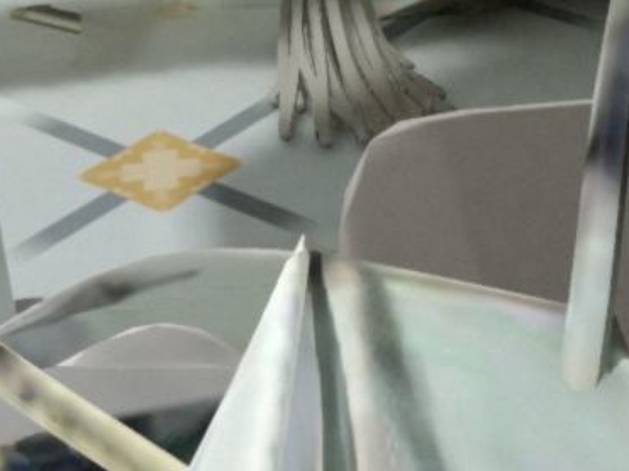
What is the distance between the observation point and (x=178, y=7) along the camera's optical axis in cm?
161.8

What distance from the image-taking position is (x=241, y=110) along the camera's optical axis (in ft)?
4.733

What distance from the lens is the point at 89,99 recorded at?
4.828 feet

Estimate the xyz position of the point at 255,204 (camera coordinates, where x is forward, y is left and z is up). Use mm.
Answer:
(1316, 45, 24)

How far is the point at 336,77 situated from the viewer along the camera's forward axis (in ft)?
4.730

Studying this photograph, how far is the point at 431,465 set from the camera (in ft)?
0.855

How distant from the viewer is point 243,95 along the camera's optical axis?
146.5 centimetres

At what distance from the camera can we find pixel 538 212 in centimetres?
48.7

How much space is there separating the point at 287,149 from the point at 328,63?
0.356 feet

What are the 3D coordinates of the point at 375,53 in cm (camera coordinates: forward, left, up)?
(146.4, -5.3, 15.8)

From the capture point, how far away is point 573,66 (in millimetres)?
1486

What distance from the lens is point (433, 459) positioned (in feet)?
0.858

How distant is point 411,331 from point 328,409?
2.1 centimetres

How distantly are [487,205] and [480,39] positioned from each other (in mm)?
1065

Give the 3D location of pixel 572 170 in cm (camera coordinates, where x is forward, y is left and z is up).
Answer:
(50.6, -7.8, 2.0)
